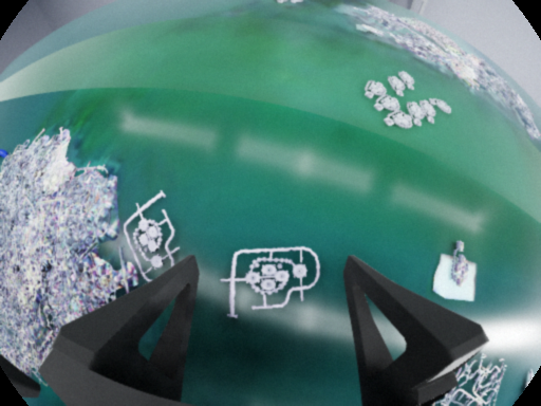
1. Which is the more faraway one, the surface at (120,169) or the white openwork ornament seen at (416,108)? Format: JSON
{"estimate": "white openwork ornament seen at (416,108)"}
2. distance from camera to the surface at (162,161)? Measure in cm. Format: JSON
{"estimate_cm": 14.7}
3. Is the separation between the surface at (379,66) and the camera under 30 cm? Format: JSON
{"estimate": true}
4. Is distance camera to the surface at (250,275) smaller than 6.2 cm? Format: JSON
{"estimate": false}
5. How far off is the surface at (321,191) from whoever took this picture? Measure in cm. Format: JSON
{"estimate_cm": 13.9}
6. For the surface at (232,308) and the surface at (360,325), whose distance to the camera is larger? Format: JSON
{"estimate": "surface at (232,308)"}
